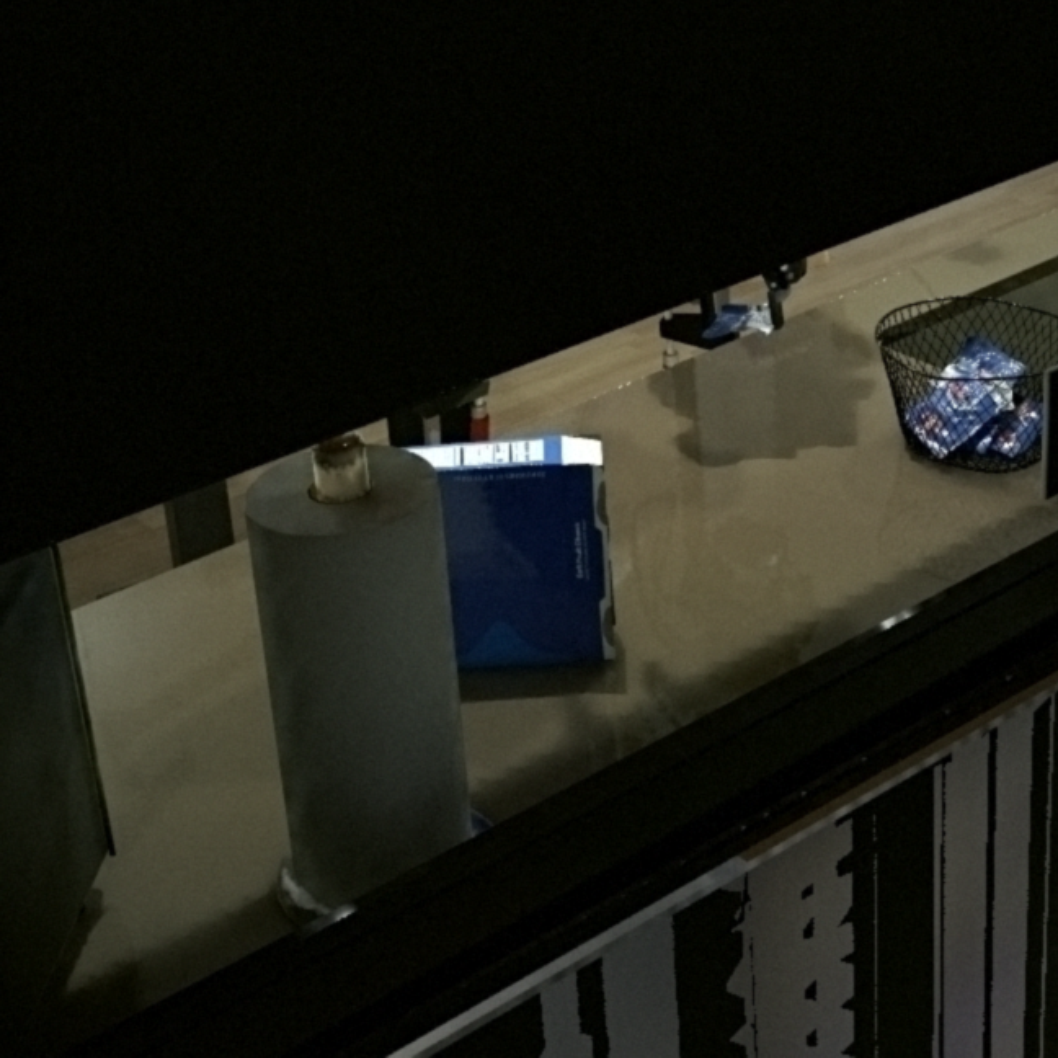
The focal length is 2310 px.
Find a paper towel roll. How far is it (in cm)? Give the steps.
Pixel: (394, 639)
Edge pixels: (268, 686), (456, 661)
Apparent size = sqrt((456 - 268)^2 + (686 - 661)^2) = 190 px
Physical size ≈ 12.5 cm
Depth = focal length * physical size / apparent size = 2310 * 12.5 / 190 = 152.0 cm
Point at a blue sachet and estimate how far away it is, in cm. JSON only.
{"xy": [732, 317], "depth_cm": 218.1}
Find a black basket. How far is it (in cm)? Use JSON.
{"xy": [913, 441], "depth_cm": 216.9}
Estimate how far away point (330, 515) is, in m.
1.470
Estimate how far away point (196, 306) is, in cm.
121.1
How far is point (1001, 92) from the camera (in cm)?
156.5
